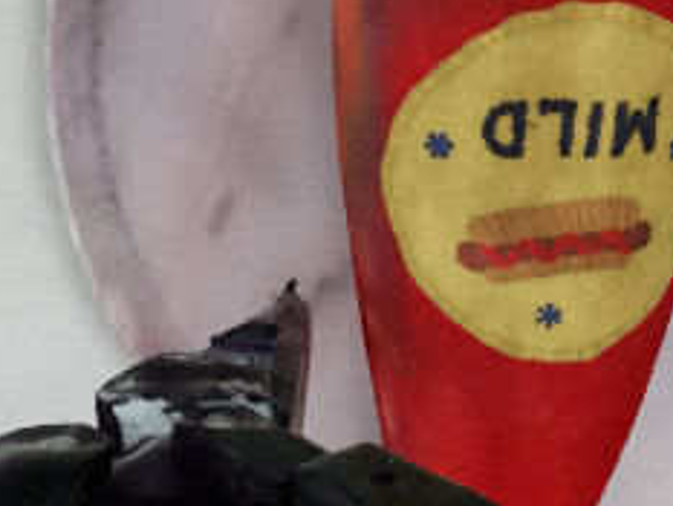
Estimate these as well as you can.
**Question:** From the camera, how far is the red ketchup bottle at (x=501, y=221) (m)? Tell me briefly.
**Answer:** Its depth is about 0.141 m.

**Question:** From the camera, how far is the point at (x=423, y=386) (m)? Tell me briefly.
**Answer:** Its depth is about 0.169 m.

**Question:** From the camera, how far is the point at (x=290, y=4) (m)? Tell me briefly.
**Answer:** Its depth is about 0.212 m.

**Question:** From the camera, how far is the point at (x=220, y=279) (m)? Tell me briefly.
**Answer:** Its depth is about 0.231 m.

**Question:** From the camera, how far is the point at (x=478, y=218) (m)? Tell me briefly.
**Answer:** Its depth is about 0.142 m.

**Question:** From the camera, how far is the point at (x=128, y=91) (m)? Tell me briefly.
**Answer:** Its depth is about 0.220 m.

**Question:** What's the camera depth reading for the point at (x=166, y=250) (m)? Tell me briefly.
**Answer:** It's 0.230 m away.

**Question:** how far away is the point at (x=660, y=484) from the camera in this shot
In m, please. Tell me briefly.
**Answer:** Somewhere near 0.239 m.

